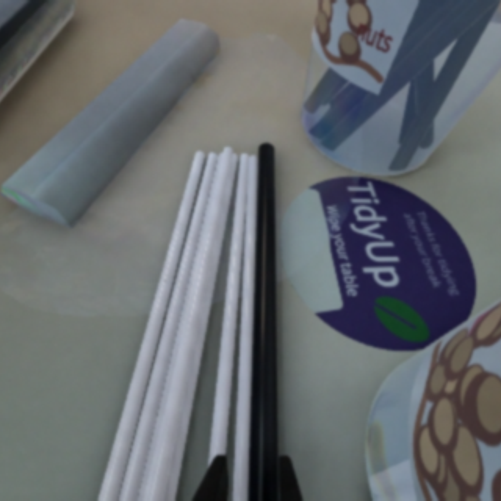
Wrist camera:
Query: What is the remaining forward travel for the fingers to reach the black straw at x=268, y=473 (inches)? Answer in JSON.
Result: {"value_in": 0.3}
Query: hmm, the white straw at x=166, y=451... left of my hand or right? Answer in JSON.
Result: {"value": "left"}
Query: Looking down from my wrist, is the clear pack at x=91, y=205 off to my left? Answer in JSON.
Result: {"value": true}
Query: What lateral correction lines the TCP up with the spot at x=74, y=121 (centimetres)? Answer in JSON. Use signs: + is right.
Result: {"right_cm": -10.9}
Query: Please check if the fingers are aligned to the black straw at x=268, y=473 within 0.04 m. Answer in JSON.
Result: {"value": true}
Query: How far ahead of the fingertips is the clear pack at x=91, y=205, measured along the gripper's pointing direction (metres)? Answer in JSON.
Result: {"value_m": 0.103}
